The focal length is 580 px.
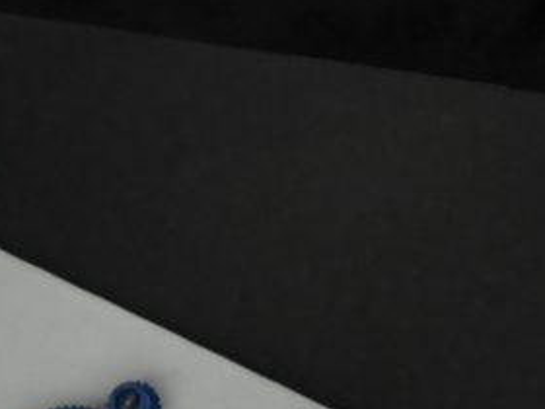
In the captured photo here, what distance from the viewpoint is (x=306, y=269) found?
309mm

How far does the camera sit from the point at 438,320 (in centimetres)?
29.4

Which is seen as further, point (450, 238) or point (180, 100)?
point (180, 100)

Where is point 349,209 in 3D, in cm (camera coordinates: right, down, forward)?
(4.3, 0.2, 32.8)

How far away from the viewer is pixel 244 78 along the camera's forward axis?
38.0 centimetres

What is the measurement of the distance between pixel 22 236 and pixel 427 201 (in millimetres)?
223

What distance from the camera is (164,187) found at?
1.100 feet

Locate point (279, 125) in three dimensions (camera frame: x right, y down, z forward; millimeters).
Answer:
(5, -49, 359)

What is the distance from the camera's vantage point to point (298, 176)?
1.114 ft

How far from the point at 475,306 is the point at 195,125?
19.1 cm

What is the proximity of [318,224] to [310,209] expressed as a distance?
0.035ft

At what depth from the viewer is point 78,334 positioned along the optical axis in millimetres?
285

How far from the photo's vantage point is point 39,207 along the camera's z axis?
329 millimetres

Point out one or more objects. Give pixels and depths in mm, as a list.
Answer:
- small blue gear (141, 390): 251 mm

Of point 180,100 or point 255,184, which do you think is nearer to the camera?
point 255,184

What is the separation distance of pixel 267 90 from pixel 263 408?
0.20m

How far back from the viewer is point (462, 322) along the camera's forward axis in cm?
29.3
